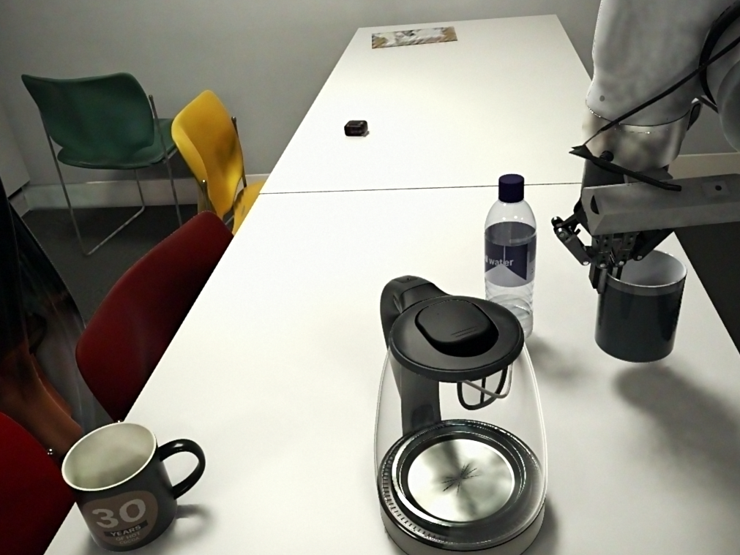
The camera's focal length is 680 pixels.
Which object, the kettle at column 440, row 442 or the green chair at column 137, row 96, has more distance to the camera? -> The green chair
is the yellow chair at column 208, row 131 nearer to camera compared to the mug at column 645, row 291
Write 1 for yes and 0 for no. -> 0
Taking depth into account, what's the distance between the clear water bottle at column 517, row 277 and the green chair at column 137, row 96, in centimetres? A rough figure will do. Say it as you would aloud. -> One hundred ninety centimetres
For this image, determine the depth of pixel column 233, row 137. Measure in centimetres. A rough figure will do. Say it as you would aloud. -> Two hundred four centimetres
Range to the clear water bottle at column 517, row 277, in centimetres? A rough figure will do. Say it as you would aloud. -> Eighty-two centimetres
